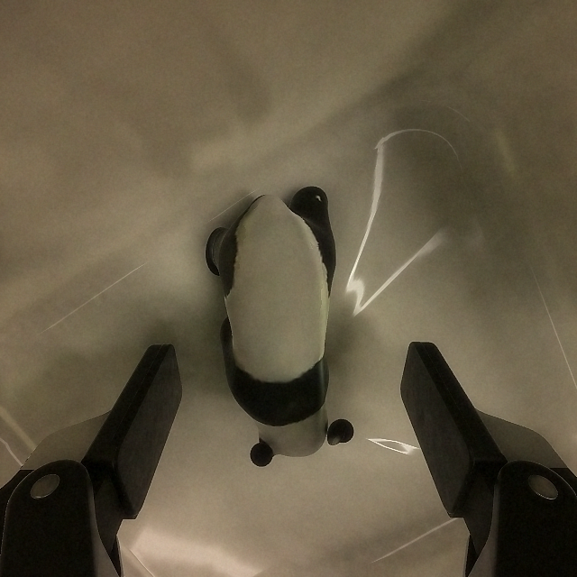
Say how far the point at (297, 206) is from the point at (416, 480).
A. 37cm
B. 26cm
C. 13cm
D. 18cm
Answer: C. 13cm
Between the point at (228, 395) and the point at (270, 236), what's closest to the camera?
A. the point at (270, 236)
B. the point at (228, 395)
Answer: A. the point at (270, 236)
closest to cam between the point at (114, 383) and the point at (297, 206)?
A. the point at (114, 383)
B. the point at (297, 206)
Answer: B. the point at (297, 206)
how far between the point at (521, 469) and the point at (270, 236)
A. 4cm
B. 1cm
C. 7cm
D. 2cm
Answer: C. 7cm
